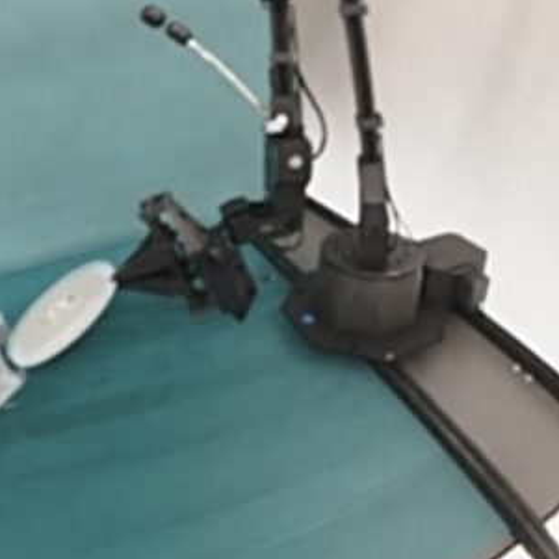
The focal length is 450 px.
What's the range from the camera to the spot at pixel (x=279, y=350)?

20.6 inches

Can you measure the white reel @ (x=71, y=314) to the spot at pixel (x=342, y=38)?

35.6 inches

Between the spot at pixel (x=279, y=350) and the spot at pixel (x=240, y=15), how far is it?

22.9 inches

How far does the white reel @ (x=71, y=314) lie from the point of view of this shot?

18.9 inches

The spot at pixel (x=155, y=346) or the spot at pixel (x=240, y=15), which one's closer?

The spot at pixel (x=155, y=346)

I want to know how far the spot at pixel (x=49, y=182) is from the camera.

26.8 inches

